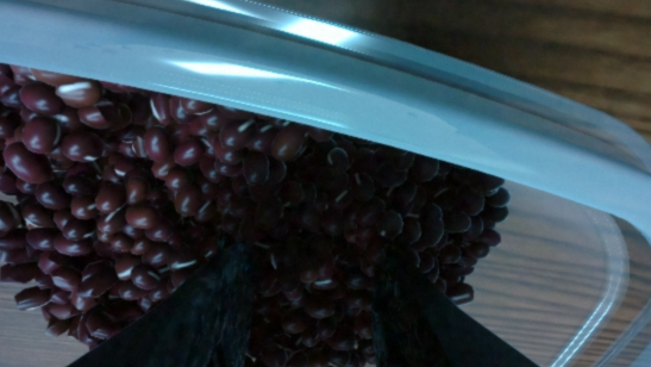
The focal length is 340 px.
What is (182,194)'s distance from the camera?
8.7 centimetres

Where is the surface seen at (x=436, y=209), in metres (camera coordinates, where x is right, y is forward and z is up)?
(0.030, 0.091, -0.007)

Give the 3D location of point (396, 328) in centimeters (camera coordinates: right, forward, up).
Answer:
(1.4, 6.9, -2.9)

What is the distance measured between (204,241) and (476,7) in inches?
4.13

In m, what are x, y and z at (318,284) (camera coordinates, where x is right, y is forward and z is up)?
(-0.002, 0.098, -0.028)

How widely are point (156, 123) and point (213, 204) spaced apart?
2.8 cm

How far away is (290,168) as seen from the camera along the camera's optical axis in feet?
0.30

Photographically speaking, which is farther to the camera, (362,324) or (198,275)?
(362,324)

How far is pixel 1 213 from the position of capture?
0.271 ft

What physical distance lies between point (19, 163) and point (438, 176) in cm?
9.9

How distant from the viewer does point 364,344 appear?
0.367ft

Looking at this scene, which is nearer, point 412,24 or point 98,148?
point 98,148

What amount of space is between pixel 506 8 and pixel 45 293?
0.515ft

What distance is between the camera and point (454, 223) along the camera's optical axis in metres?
0.09

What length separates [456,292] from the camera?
10.3 cm

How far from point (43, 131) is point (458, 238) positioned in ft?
0.34

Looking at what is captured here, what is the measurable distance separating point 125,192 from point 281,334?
0.07 metres

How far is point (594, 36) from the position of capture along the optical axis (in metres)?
0.10

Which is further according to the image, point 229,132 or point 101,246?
point 101,246

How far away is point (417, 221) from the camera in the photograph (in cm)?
9.3

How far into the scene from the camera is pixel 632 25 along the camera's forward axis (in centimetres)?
10.0
